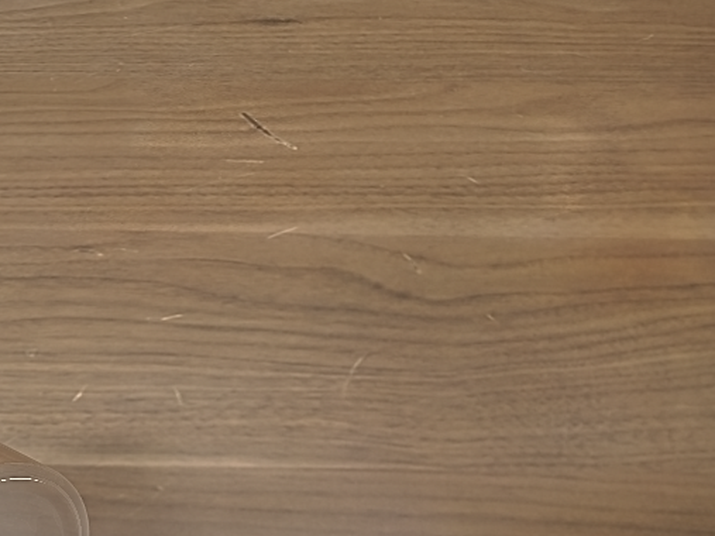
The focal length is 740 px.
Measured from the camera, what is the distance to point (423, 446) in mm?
298

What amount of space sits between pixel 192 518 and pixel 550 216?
7.70 inches

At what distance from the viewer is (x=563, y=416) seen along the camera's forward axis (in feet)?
0.968

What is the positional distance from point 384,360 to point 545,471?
0.080m

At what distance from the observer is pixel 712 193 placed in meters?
0.333

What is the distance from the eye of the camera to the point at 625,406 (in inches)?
11.53

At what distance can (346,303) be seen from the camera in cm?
33.3

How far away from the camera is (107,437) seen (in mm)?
319

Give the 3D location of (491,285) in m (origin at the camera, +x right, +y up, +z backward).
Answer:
(0.061, -0.008, -0.327)

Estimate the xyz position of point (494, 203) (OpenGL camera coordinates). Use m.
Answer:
(0.066, 0.031, -0.347)

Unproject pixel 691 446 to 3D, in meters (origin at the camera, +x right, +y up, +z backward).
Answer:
(0.133, -0.071, -0.281)

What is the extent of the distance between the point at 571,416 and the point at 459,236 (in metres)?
0.097

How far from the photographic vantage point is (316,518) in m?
0.292

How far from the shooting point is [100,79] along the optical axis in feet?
1.363

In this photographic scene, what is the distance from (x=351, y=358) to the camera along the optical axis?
1.050 ft
